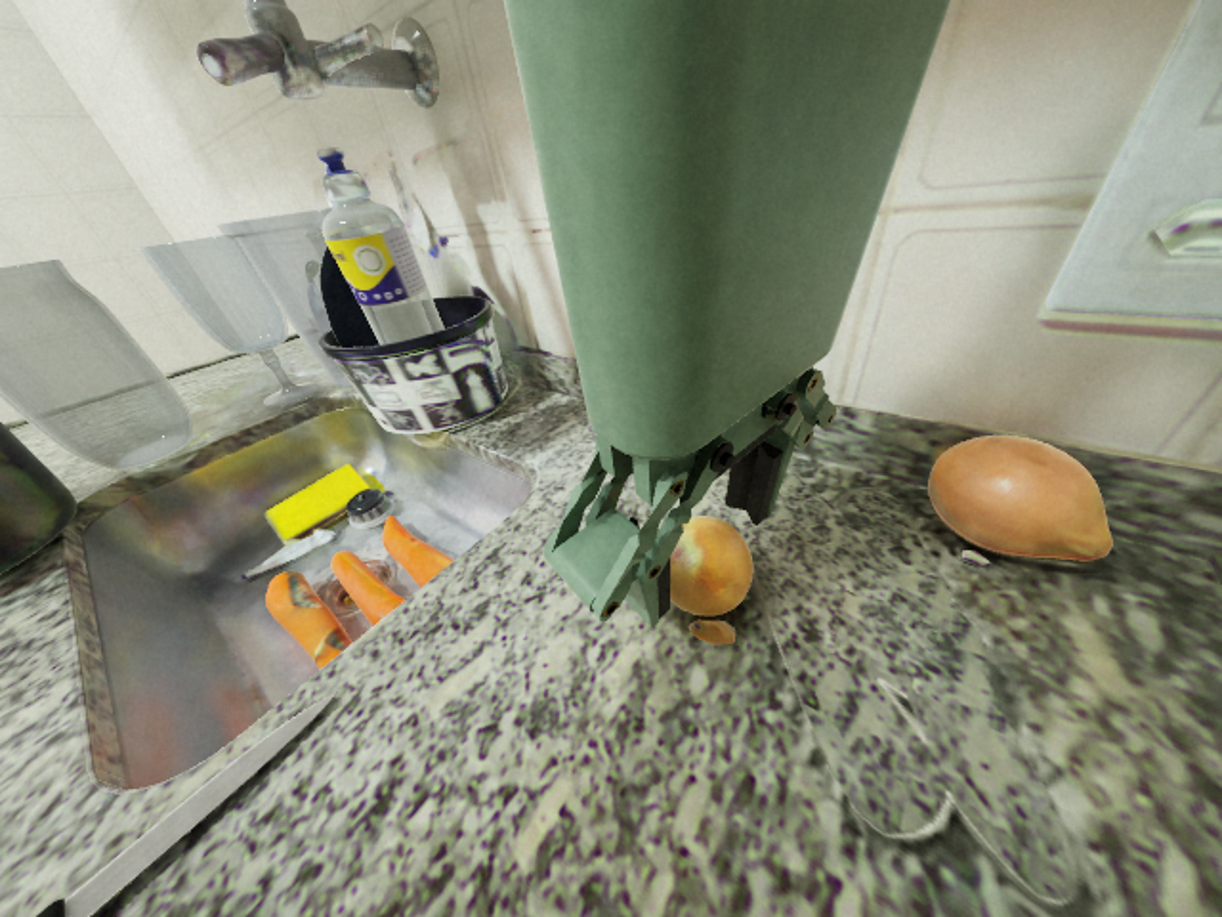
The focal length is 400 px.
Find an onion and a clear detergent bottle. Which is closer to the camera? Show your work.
Onion: pixel (1030, 495), depth ≈ 18.6 cm
Clear detergent bottle: pixel (379, 232), depth ≈ 30.8 cm
Depths: 18.6 < 30.8
Closer: onion
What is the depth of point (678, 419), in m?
0.10
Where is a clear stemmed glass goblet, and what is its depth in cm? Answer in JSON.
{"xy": [233, 289], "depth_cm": 43.8}
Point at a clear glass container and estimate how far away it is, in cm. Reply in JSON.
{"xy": [90, 402], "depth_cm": 37.0}
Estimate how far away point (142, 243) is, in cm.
113.3
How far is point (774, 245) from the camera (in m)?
0.08
